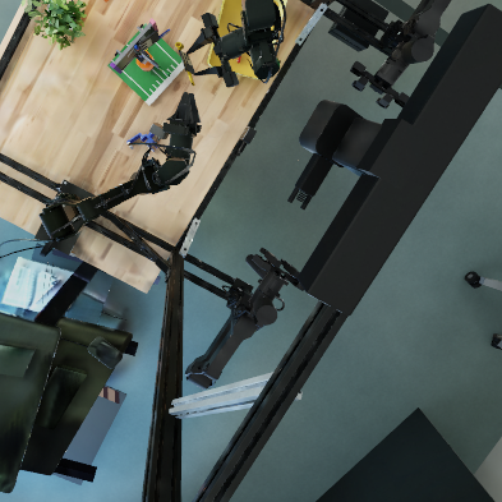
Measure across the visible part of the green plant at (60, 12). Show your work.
Actual span ≈ 14.1 cm
Opposite edges: (39, 22), (85, 2)
Apparent span = √((85 − 39)² + (22 − 2)²) = 50 px
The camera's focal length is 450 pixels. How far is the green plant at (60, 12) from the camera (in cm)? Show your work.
Distance from the camera = focal length × actual span / apparent span = 450 × 14.1 / 50 = 126.9 cm
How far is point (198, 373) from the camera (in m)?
1.324
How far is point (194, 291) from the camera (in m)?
2.331
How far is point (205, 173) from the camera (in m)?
1.437
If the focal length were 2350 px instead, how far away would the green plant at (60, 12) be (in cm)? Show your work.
Distance from the camera = focal length × actual span / apparent span = 2350 × 14.1 / 50 = 662.7 cm
